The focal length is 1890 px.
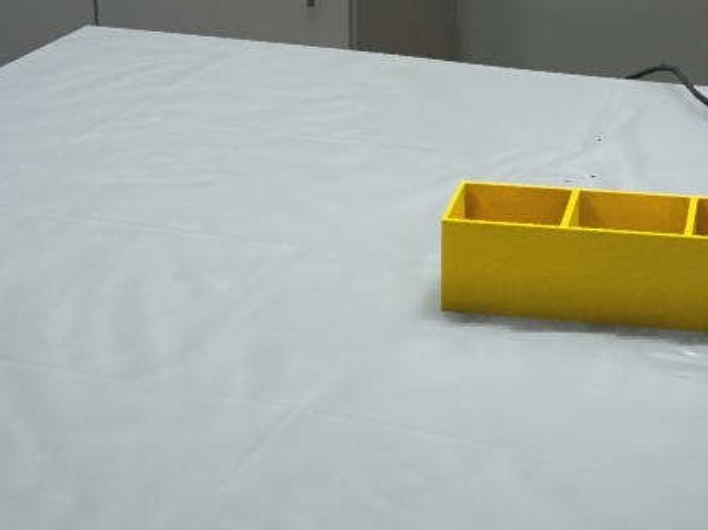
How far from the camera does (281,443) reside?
667 millimetres

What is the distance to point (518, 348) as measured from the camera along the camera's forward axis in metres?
0.740

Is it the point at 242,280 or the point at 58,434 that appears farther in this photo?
the point at 242,280

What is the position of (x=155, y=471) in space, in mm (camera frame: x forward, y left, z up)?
(649, 69, -71)

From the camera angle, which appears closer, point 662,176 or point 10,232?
point 10,232

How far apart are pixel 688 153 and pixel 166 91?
30.1 centimetres

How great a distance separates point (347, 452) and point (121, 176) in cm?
31.8

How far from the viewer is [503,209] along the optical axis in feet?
2.631

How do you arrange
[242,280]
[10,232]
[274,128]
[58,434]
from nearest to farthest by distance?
[58,434] < [242,280] < [10,232] < [274,128]

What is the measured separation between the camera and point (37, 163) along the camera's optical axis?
37.68 inches

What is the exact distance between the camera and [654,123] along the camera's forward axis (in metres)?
1.008

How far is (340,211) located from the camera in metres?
0.887

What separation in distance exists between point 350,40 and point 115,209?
5.711 ft

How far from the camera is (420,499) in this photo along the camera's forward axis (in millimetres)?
629

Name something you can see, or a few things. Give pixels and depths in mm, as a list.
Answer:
- yellow box [664, 285]: 749 mm

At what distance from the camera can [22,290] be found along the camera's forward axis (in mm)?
800

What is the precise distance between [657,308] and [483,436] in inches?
4.71

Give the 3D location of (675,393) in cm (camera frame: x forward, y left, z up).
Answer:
(70.2, -12.0, -4.8)
